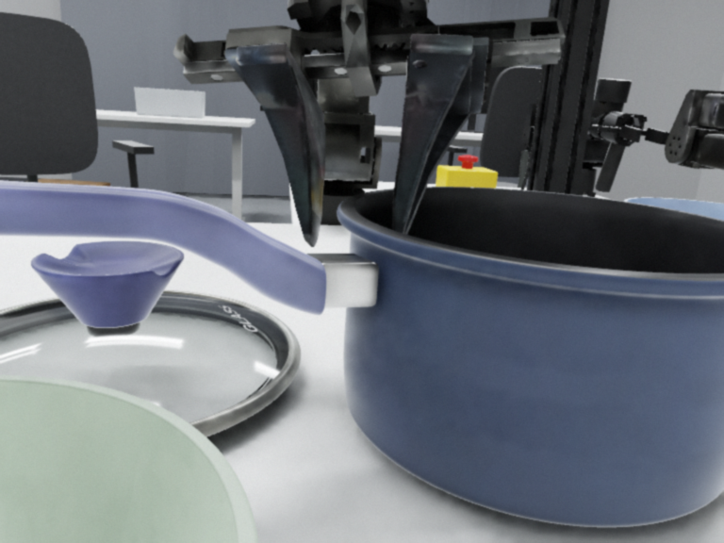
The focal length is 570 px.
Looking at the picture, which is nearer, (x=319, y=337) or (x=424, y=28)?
(x=424, y=28)

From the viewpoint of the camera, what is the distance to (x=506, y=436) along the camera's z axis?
0.566ft

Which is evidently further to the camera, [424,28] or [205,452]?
[424,28]

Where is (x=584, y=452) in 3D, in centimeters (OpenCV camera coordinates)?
(6.5, 5.3, 16.8)

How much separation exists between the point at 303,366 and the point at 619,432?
15.6 cm

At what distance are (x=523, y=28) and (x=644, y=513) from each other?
0.190m

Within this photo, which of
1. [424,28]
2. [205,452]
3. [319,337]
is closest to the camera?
[205,452]

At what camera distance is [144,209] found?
0.163 m

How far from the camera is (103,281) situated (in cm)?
22.6

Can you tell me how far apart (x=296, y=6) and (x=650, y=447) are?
20.8 cm

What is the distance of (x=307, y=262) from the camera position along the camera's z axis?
7.15 inches

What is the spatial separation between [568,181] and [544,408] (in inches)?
25.80

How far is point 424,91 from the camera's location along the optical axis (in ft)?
0.756

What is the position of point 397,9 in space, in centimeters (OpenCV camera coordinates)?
(1.5, -11.2, 24.6)

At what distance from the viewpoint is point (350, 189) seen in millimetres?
627

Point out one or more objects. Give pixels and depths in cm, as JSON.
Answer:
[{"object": "blue saucepan", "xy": [550, 324], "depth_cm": 16.0}]

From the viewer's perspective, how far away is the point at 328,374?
27.6 cm

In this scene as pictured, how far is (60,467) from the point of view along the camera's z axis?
135 mm
